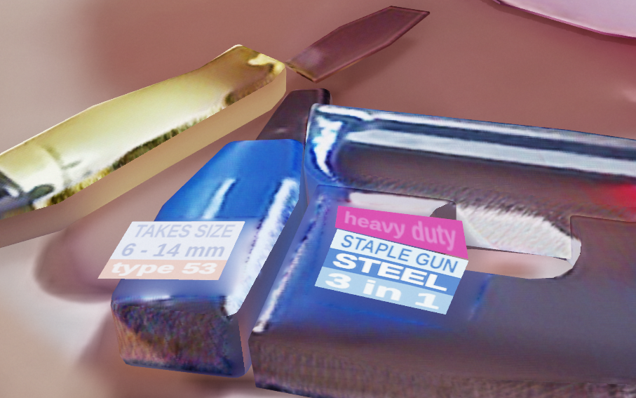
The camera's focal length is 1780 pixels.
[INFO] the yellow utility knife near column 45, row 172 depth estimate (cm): 67.7
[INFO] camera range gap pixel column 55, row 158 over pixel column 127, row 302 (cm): 9.1
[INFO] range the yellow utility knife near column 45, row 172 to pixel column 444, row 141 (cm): 15.4
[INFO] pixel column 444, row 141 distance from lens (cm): 64.2
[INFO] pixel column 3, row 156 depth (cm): 68.8
